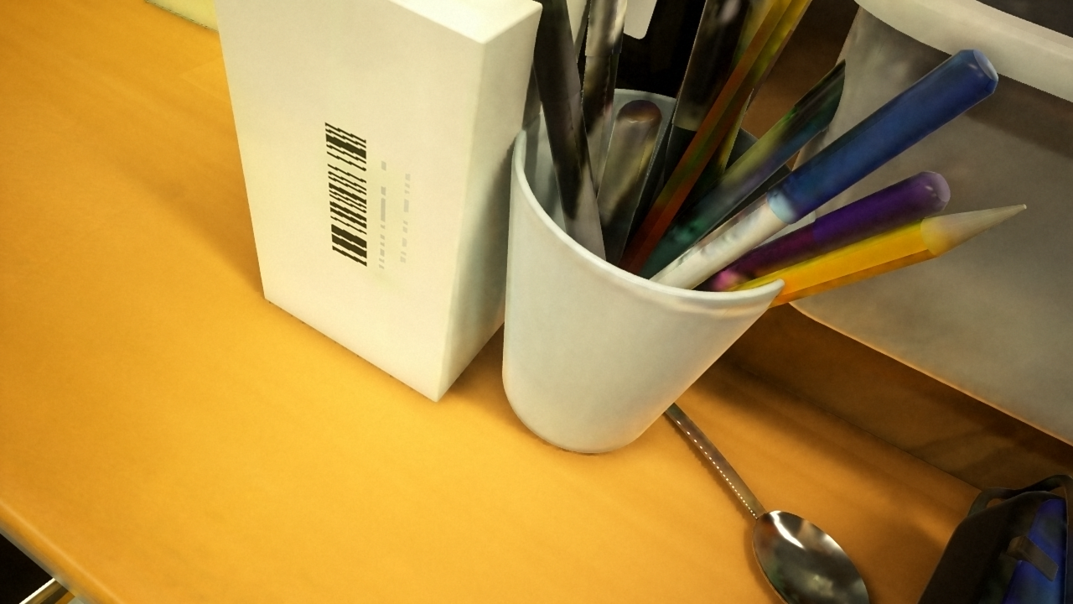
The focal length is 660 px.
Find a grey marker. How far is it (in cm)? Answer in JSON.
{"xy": [623, 152], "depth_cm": 15.3}
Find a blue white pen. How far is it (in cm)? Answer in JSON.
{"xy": [907, 117], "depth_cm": 11.7}
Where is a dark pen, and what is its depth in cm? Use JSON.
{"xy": [577, 179], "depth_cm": 16.2}
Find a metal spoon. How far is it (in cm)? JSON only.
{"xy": [806, 564], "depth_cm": 20.1}
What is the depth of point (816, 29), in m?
0.346
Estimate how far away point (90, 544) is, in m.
0.168
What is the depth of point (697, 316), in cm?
14.1
